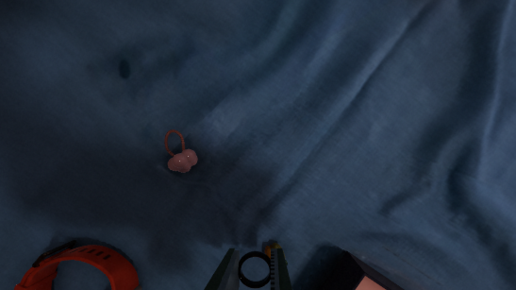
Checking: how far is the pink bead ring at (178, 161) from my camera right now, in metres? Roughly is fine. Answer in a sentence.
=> Measured from the camera, the pink bead ring at (178, 161) is 0.14 metres away.
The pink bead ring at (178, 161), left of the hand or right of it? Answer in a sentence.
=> The pink bead ring at (178, 161) is positioned to the gripper's left.
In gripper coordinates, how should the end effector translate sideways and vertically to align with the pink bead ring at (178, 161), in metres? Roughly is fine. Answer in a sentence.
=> The in-plane displacement from the gripper axis to the pink bead ring at (178, 161) amounts to 0.05 metres left and 0.07 metres up.
